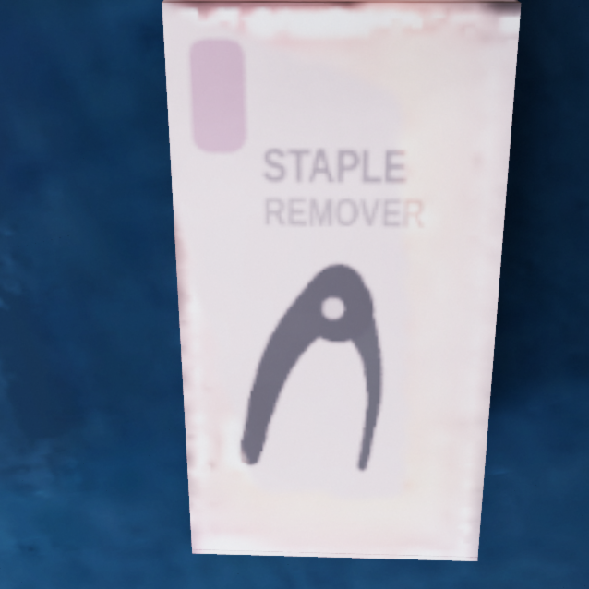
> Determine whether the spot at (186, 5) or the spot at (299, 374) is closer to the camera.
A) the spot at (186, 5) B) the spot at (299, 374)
A
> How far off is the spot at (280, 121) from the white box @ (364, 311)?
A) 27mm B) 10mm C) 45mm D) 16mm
C
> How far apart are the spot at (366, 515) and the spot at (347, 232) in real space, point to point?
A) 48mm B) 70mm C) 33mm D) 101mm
B
